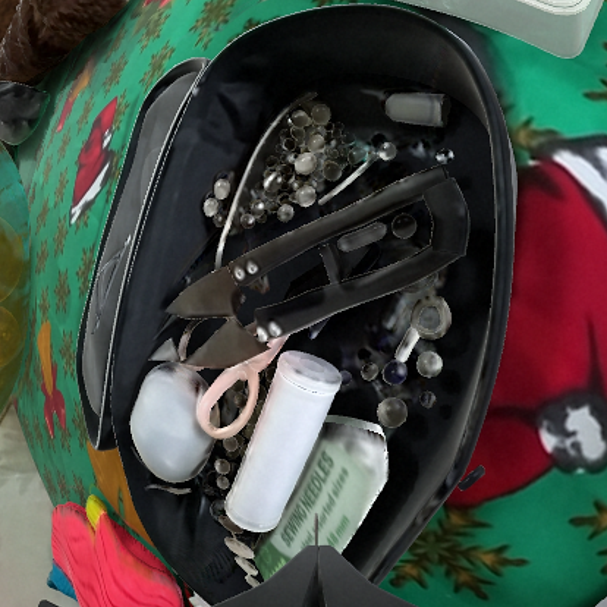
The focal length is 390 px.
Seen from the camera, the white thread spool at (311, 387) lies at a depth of 9.9 centimetres.
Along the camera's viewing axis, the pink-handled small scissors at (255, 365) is 11.3 centimetres out.
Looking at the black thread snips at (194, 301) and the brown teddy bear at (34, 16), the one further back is the brown teddy bear.
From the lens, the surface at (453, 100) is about 9.9 centimetres away.
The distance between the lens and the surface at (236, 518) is 10.9 centimetres.
